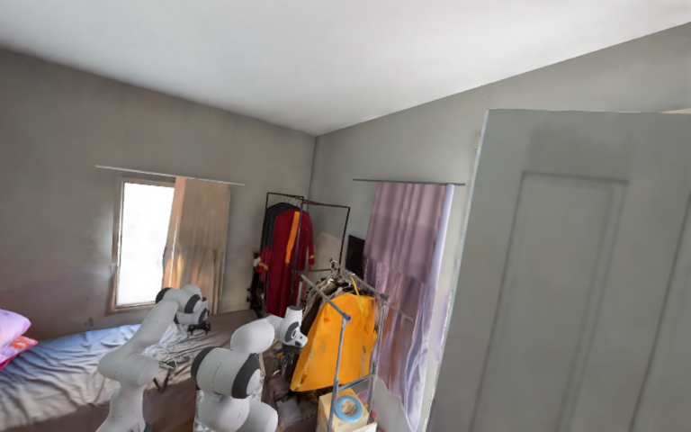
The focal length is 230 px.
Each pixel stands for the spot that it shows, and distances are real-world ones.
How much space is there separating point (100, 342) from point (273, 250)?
4.636 feet

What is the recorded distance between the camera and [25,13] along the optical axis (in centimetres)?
107.4

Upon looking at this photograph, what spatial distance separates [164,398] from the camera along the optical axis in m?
1.46

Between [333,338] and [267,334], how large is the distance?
27.06 inches

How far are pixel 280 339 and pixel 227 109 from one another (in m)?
2.04

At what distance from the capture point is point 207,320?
220.8 cm

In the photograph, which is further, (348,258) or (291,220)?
(291,220)

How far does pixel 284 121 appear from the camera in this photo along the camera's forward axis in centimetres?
228.7

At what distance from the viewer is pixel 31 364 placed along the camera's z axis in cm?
148.9

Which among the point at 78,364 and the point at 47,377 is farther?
the point at 78,364

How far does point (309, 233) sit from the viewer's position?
226.2 centimetres

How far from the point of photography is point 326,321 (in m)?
1.40

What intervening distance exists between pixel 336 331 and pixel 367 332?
0.22 m

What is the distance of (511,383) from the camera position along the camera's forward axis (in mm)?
658

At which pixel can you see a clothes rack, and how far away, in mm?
(339, 388), 1247 mm

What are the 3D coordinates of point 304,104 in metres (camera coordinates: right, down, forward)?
(-0.307, -0.834, 1.738)

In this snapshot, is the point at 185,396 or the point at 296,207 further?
the point at 296,207

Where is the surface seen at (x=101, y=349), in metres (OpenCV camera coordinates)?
(-1.797, 0.983, 1.703)
